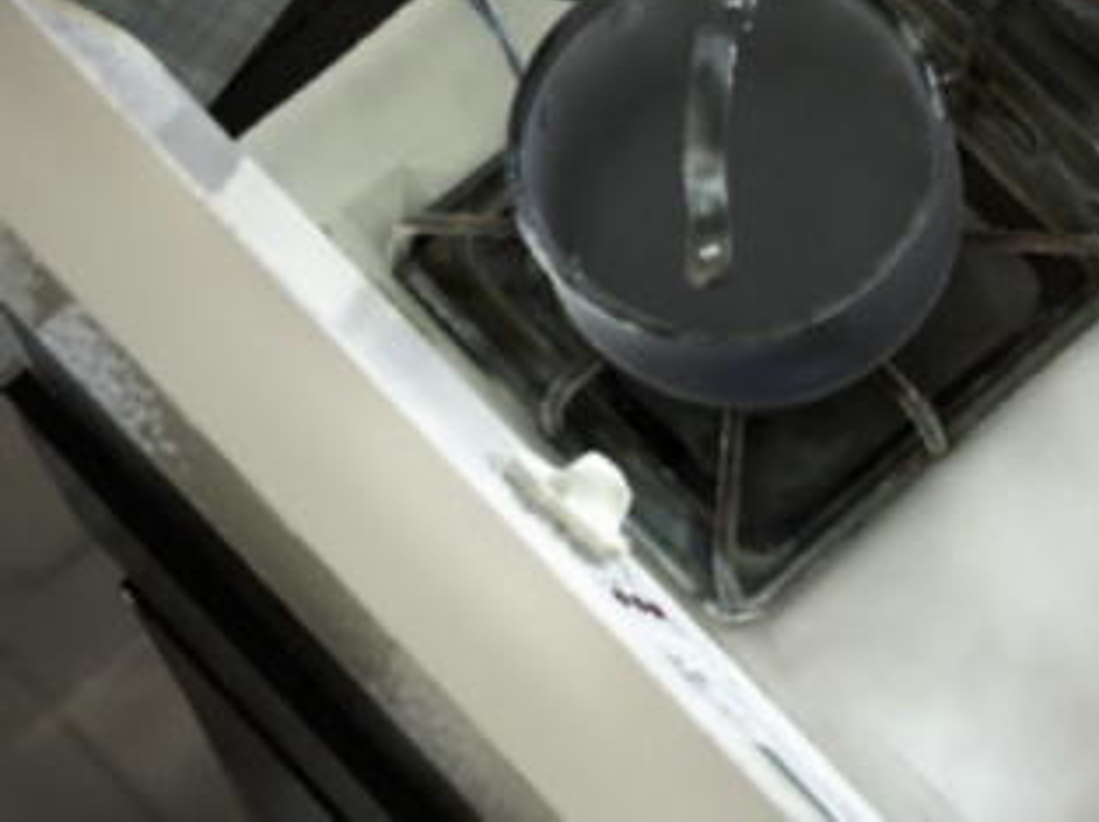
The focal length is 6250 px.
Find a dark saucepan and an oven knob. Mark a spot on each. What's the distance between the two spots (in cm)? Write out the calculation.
Dark saucepan: at (918, 274), depth ≈ 235.5 cm
Oven knob: at (600, 512), depth ≈ 219.6 cm
Offset across the image ≈ 14.1 cm
Depth offset = 235.5 − 219.6 = 15.9 cm
Total distance = √(offset across the image² + depth offset²) = √(14.1² + 15.9²) = 21.3 cm
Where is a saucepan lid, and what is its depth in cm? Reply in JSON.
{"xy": [813, 155], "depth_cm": 233.3}
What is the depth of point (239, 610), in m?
2.452
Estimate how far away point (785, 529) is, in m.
2.437
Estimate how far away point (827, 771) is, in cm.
221.2
